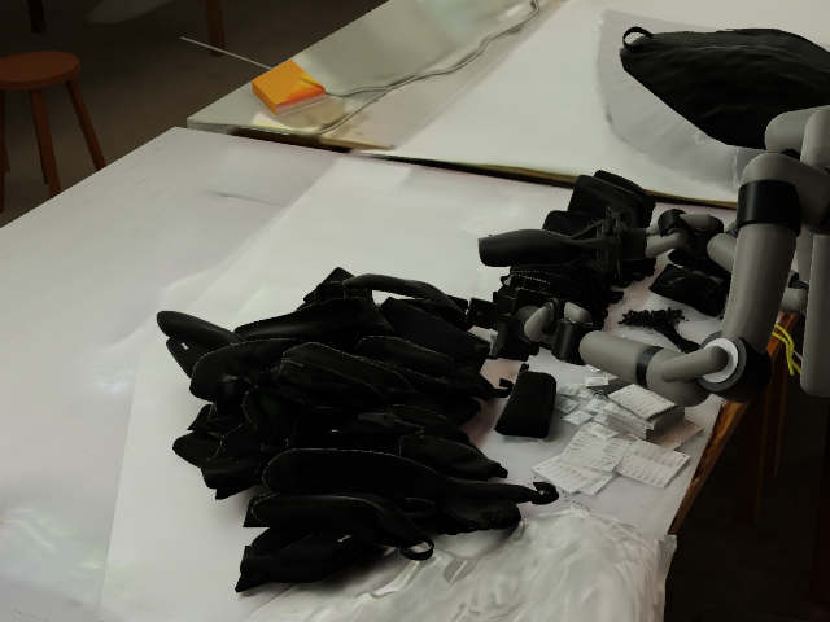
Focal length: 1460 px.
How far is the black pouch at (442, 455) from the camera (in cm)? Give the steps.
True span ≈ 15.4 cm
Edge pixels: (400, 441), (496, 473)
Span in pixels = √((496 - 400)² + (473 - 441)²) = 101 px
Distance from the camera = focal length × true span / span in pixels = 1460 × 15.4 / 101 = 222.6 cm
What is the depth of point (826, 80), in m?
3.484
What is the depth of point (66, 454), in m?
2.431
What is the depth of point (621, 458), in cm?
232.9
